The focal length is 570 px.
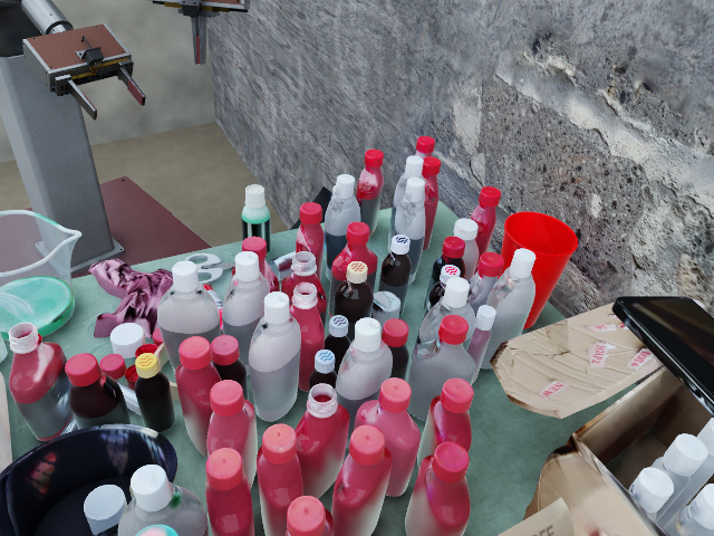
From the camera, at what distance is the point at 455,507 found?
1.689 feet

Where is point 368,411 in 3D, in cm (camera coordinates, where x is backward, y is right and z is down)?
(-59.5, 1.2, 14.9)

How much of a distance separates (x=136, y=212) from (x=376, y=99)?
85.6 centimetres

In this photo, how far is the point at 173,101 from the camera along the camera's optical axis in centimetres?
274.8

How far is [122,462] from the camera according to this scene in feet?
2.051

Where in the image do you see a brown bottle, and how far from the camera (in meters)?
(392, 268), 0.799 meters

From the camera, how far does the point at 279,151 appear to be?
7.013ft

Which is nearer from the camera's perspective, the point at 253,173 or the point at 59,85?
the point at 59,85

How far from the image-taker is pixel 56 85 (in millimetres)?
966

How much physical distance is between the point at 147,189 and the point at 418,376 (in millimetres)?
2029

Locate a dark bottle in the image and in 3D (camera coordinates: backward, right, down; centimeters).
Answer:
(93, 401), at (-59.5, -27.5, 13.9)

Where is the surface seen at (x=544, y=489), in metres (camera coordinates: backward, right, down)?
(-0.500, 0.164, 0.193)

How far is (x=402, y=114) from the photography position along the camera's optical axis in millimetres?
1282

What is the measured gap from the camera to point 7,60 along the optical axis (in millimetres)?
1176

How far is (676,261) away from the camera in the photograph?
0.726m

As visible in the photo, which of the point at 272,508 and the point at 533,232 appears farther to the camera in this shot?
the point at 533,232

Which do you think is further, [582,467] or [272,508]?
[272,508]

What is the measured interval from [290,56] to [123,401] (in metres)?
1.416

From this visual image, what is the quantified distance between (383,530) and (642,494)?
27.2cm

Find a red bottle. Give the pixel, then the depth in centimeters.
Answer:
[220, 469], 47.9 centimeters
